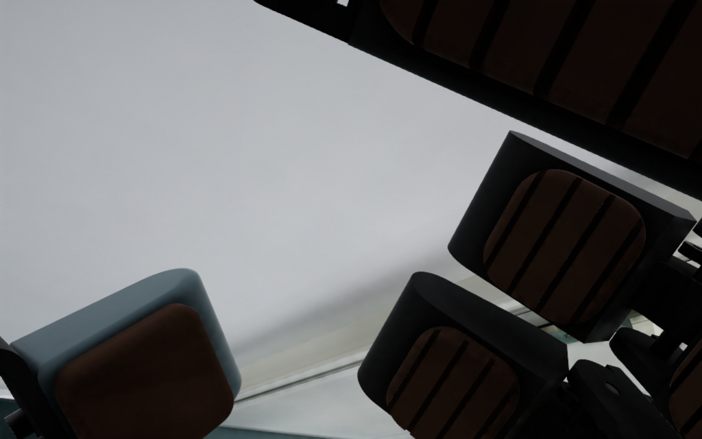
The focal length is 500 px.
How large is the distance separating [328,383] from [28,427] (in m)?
0.857

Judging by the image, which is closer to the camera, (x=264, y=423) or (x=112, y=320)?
(x=112, y=320)

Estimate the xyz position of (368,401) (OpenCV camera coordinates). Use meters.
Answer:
(0.036, 0.372, 1.016)

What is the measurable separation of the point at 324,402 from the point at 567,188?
3.402 feet

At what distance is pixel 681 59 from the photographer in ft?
0.070

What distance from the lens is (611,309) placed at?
6.3 cm

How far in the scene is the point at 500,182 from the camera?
68mm

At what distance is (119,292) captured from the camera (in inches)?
2.89

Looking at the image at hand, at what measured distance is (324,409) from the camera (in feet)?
3.557

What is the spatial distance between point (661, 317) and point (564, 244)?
0.051 feet

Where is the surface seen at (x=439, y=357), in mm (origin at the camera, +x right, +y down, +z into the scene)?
(12, 19, 68)

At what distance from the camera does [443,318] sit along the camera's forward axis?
0.228 ft

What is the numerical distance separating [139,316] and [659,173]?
0.060 metres

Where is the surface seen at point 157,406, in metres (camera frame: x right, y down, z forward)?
(-0.024, 0.024, 0.063)

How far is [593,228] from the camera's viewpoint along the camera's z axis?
0.199 ft

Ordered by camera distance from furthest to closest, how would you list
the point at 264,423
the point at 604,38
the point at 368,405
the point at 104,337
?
the point at 264,423
the point at 368,405
the point at 104,337
the point at 604,38

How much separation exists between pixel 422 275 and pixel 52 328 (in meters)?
0.053

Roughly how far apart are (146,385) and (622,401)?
0.205 feet

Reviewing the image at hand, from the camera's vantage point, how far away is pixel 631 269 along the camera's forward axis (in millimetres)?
60

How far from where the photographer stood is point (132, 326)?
0.063 metres

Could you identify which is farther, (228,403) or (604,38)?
(228,403)

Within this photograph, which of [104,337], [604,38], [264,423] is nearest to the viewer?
[604,38]

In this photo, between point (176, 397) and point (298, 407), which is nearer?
point (176, 397)
